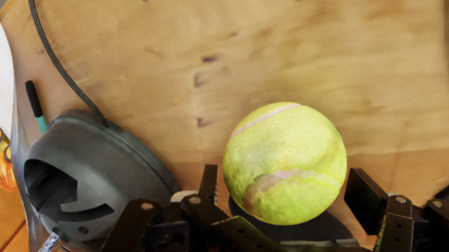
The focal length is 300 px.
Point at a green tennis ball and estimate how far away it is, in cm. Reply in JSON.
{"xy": [285, 141], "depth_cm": 11.9}
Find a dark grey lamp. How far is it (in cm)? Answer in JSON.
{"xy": [114, 173], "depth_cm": 21.1}
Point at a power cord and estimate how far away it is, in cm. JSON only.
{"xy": [59, 68], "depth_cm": 19.7}
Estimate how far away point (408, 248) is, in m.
0.074
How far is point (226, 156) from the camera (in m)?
0.139
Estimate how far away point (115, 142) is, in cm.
22.6
